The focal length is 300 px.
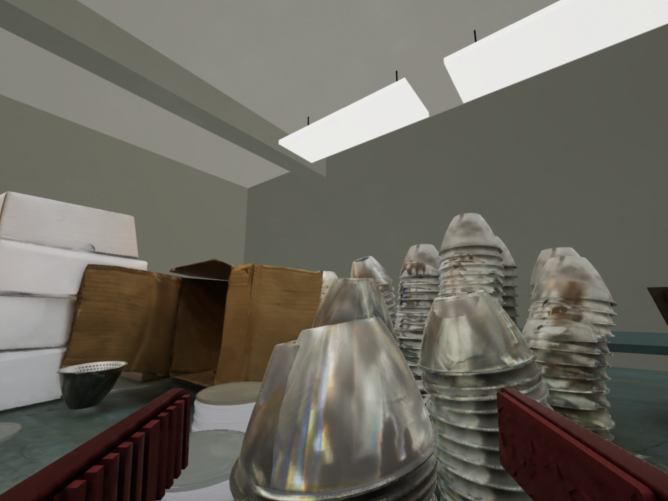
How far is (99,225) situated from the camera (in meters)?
0.487

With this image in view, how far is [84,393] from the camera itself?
362mm

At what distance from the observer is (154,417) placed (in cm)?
7.6

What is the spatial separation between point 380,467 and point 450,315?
13.1cm

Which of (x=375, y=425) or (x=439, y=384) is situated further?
(x=439, y=384)

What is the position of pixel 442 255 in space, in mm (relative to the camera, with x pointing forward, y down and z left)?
(389, 8, -142)

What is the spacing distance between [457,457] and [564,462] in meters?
0.140

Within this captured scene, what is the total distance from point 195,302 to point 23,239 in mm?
264

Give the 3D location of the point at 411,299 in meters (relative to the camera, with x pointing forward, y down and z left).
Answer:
(0.424, 0.071, -0.112)

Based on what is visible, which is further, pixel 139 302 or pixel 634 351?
pixel 634 351

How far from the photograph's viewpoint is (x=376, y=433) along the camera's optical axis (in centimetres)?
8.9

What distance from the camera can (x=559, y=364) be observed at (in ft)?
0.916

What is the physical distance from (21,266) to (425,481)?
558 mm

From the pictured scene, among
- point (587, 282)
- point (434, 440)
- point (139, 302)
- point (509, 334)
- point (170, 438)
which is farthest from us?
point (139, 302)

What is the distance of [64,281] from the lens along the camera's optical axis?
443mm

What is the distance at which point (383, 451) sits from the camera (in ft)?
0.285

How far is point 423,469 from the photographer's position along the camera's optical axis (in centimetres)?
9.6
